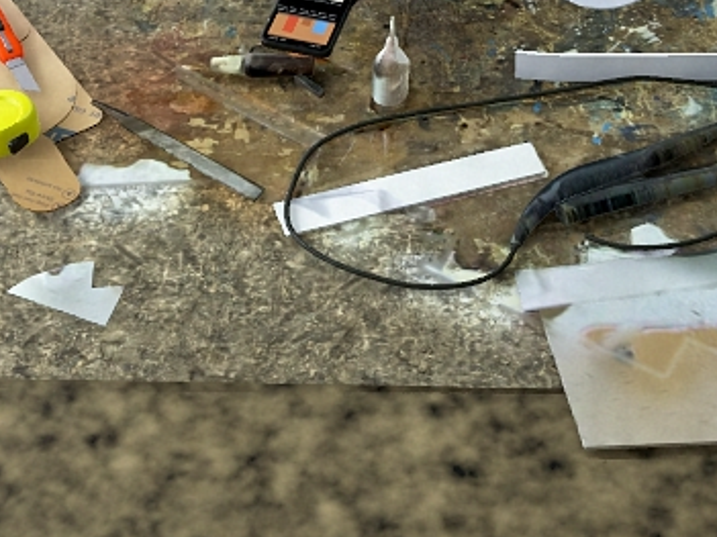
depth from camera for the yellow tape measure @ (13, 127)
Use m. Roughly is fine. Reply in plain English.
The distance from the camera to the yellow tape measure @ (13, 127) is 2.0 metres.
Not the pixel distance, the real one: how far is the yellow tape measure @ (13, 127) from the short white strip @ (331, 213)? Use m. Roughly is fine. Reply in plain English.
The distance of the yellow tape measure @ (13, 127) from the short white strip @ (331, 213) is about 0.4 metres.
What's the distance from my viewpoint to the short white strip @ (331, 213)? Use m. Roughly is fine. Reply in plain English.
The camera's distance to the short white strip @ (331, 213) comes out to 2.0 metres.
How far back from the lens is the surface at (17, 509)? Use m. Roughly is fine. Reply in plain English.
The range from the camera to the surface at (17, 509) is 1.7 metres.
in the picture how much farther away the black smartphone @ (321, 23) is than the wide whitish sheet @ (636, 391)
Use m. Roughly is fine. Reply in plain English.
From the viewpoint, the black smartphone @ (321, 23) is farther than the wide whitish sheet @ (636, 391) by approximately 0.3 metres.
